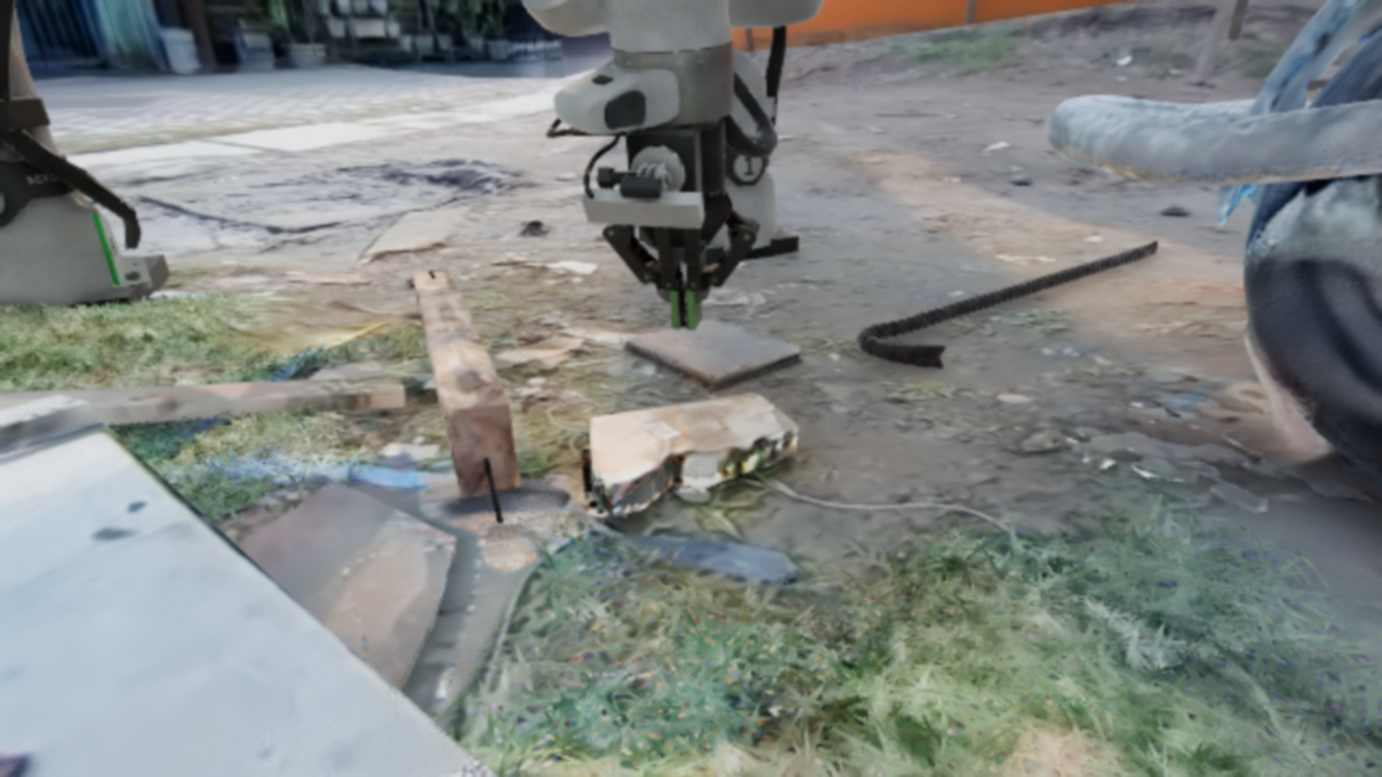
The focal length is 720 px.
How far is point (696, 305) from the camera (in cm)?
62.7
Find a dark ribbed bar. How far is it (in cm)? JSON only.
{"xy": [877, 333], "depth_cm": 68.9}
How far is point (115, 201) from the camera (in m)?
0.750
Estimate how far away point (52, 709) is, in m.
0.219
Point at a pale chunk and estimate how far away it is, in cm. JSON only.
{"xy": [672, 454], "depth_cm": 44.2}
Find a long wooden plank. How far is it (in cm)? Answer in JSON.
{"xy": [385, 389], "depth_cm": 55.7}
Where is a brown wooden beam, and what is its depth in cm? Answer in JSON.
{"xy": [456, 365], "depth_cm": 49.1}
